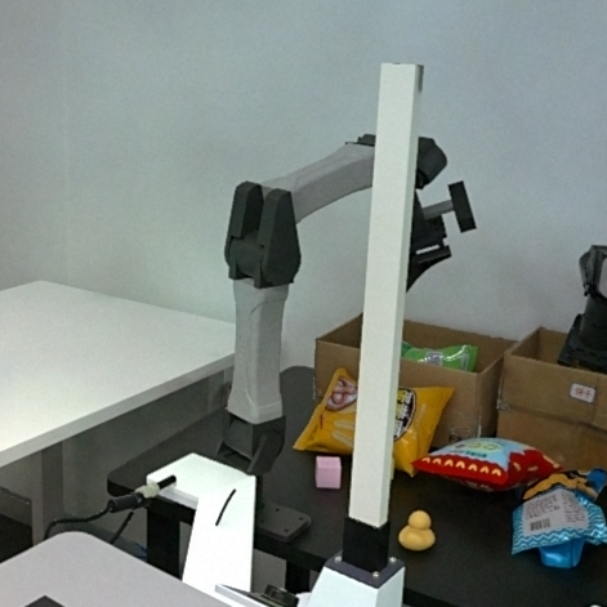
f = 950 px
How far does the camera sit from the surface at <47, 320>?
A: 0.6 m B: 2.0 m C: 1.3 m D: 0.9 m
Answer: B
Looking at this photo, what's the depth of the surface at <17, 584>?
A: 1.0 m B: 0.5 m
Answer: A
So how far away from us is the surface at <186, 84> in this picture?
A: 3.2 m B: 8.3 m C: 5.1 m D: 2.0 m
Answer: D
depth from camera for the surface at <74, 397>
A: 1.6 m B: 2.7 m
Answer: A
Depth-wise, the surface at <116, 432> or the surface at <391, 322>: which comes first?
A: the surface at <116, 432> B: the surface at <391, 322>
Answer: B
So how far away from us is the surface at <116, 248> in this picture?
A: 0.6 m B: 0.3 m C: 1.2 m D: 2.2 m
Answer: D
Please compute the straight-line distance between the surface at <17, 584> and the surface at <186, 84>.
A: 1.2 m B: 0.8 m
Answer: A
